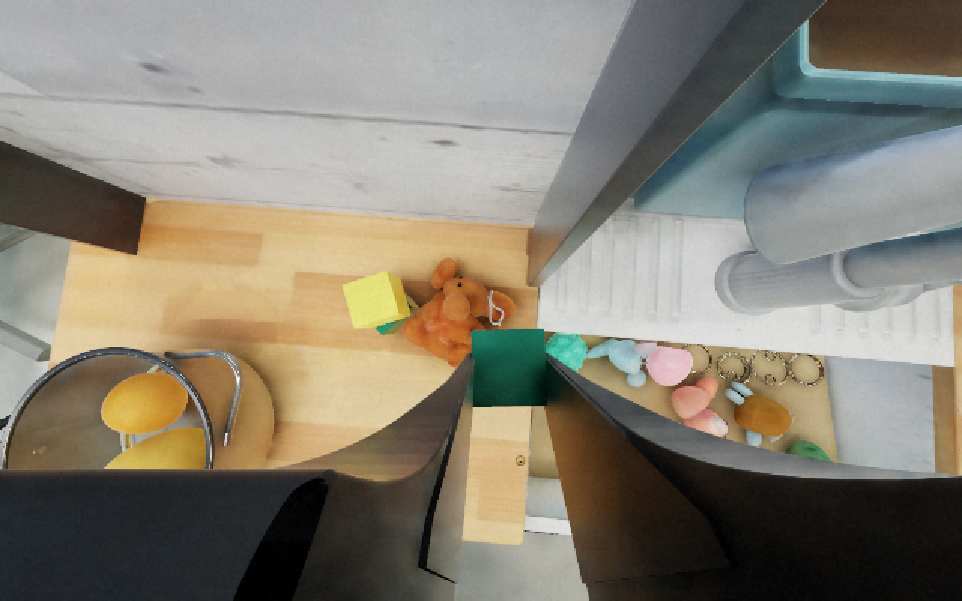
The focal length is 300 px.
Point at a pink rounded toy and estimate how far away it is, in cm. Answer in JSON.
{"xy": [666, 371], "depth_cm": 29.6}
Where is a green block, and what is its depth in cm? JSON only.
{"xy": [516, 355], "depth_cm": 11.6}
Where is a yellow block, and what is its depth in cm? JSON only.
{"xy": [381, 293], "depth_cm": 18.5}
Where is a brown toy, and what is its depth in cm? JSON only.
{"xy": [457, 299], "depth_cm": 19.3}
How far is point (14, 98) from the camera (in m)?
0.139
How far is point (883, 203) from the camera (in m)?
0.084
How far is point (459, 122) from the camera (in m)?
0.131
